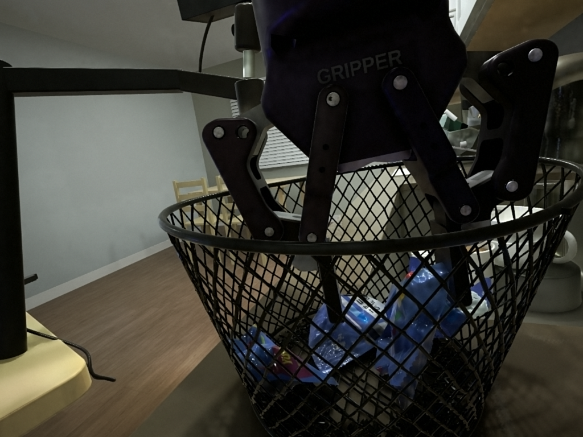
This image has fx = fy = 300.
The camera is separated from the black mesh basket @ 284,248 by 7.0 cm.
Judging by eye, the thin cord @ 101,378 is 33.3 cm from the camera.
Comparing how far the white dish @ 570,240 and the point at 120,420 are from the camera, the nearer is the white dish @ 570,240.
The distance between the camera and the point at 402,35 comes out to 11.3 cm.
The range from the camera to the point at 35,329 is 37.8 cm.
The range from the camera to the point at 77,364 is 29.3 cm.
The point at 237,166 appears at a camera distance of 12.8 cm.
